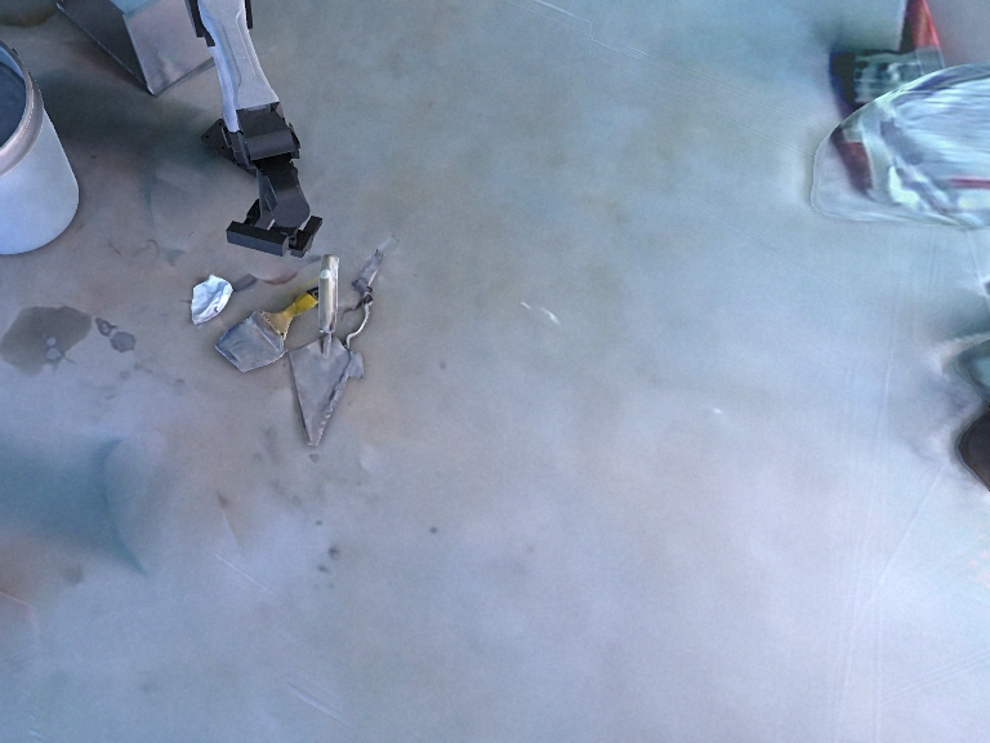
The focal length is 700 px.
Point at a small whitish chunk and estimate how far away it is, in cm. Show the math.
Location: (212, 305)
Edges: (192, 311), (229, 282)
Span in pixels = √((229 - 192)² + (311 - 282)²) = 47 px
Actual span ≈ 8.9 cm
Distance = focal length · actual span / span in pixels = 700 · 8.9 / 47 = 132.6 cm
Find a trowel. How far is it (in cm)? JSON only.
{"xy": [313, 360], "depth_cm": 136.9}
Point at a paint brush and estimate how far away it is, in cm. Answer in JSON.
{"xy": [246, 339], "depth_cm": 135.1}
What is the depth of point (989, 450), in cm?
161.3
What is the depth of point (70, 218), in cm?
134.8
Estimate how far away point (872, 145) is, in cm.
177.3
